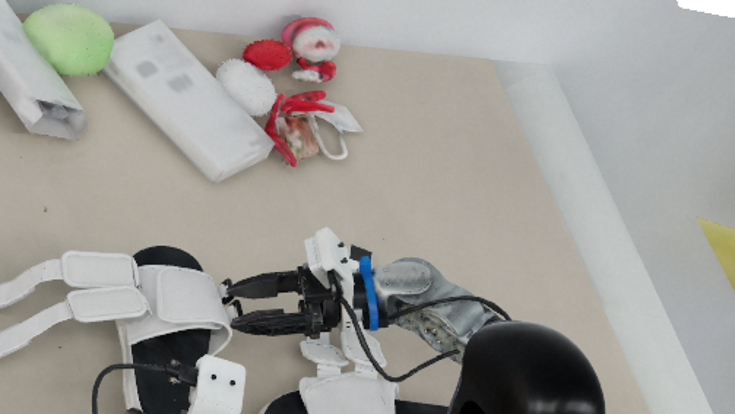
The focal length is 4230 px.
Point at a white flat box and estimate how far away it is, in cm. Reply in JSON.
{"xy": [181, 113], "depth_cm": 443.8}
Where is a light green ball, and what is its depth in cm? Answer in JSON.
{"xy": [75, 31], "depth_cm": 440.4}
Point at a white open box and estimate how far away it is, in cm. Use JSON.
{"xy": [37, 103], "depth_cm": 428.9}
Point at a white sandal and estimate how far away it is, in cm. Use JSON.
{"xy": [158, 294], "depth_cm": 411.6}
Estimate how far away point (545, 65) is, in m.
4.83
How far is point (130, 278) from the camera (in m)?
4.11
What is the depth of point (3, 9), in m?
4.40
